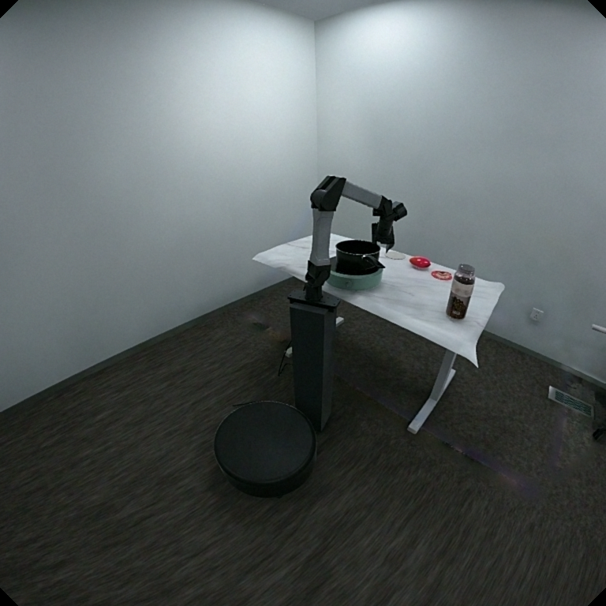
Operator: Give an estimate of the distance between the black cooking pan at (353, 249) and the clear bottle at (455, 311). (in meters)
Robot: Roughly 0.57 m
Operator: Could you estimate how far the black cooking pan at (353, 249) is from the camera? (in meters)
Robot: Roughly 1.32 m
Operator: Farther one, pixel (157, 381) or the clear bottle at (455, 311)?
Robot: Pixel (157, 381)
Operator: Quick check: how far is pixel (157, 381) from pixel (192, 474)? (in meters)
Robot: Roughly 0.76 m
